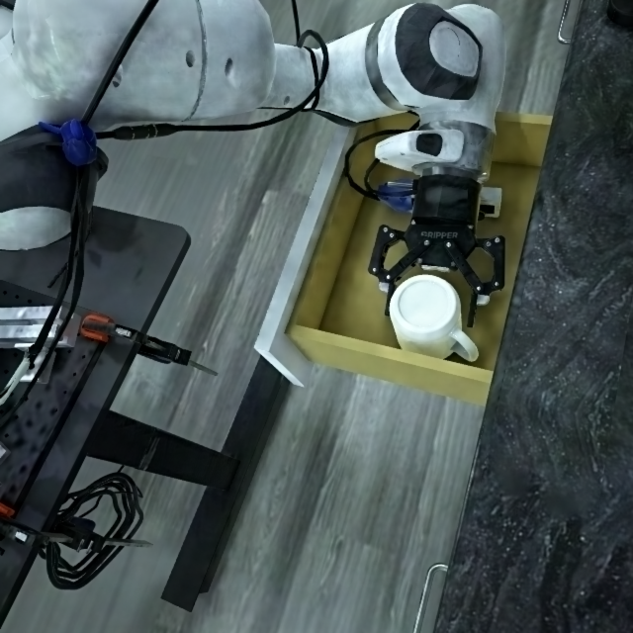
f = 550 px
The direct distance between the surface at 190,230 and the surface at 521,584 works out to 5.0 ft.
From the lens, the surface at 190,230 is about 5.7 ft away.
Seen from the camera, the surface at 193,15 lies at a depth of 1.3 ft.
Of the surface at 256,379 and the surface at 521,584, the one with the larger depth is the surface at 256,379.
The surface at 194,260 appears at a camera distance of 5.6 ft.
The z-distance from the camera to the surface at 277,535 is 4.4 ft.
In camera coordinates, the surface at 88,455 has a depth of 2.7 ft.
